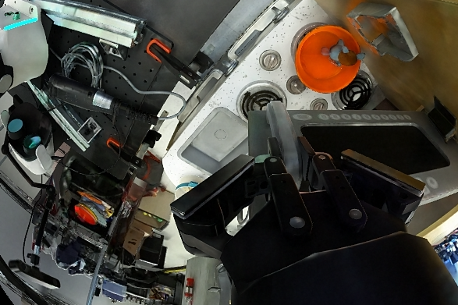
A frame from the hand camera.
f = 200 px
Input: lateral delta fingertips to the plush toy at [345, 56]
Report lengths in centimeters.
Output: right: 17.4 cm
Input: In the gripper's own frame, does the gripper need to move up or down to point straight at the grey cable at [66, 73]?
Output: up
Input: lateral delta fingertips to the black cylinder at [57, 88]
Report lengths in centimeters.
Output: left: 40.1 cm
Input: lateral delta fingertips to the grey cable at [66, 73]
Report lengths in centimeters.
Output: left: 40.0 cm
